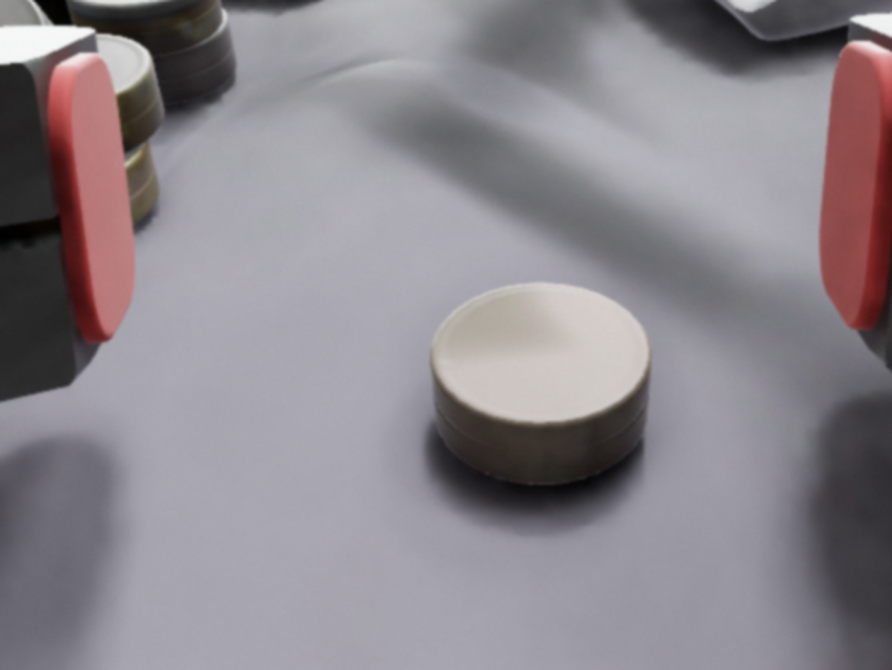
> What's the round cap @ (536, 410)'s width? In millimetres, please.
Roughly 32 millimetres
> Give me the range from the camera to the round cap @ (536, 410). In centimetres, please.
Roughly 16 centimetres
